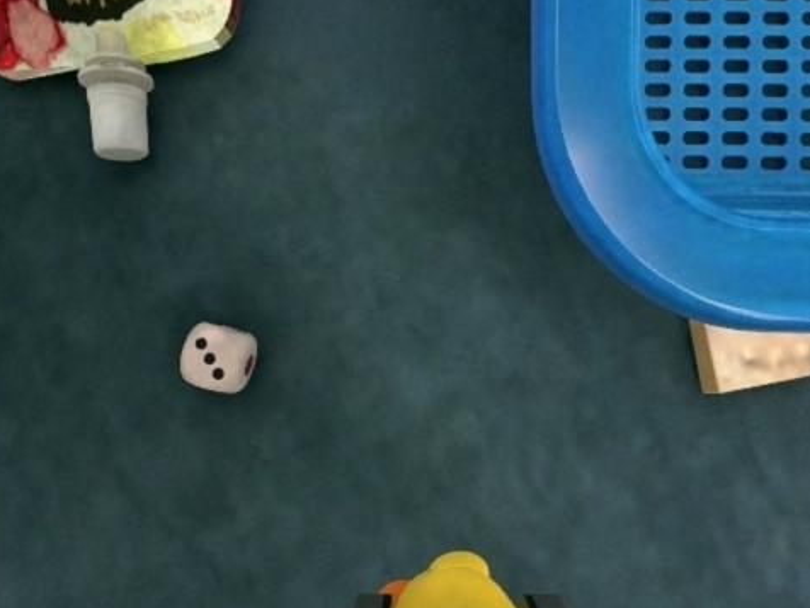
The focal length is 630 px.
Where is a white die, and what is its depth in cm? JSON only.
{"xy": [210, 368], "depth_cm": 18.0}
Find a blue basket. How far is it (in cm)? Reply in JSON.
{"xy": [647, 230], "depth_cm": 9.3}
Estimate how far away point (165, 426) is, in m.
0.198
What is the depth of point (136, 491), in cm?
19.8
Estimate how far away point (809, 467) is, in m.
0.196
